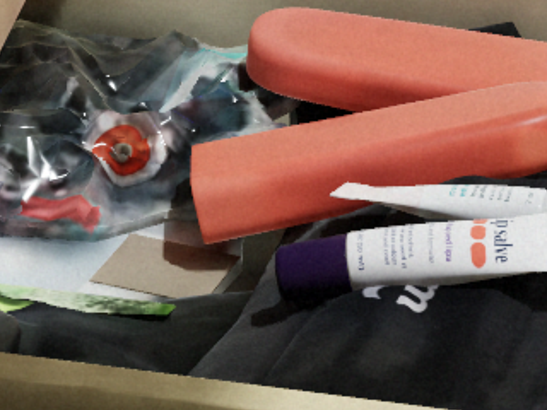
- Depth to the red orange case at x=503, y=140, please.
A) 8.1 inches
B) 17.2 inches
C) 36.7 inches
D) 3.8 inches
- C
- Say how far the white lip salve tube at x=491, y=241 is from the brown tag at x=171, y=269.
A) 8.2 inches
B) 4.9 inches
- B
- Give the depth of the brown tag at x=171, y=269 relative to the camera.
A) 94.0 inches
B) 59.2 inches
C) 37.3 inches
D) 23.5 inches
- C
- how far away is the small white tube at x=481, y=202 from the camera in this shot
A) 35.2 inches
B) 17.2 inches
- A
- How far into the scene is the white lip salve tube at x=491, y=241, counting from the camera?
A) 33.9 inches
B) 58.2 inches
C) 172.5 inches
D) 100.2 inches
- A
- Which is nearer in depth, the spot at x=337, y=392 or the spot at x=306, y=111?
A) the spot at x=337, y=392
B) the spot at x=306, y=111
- A
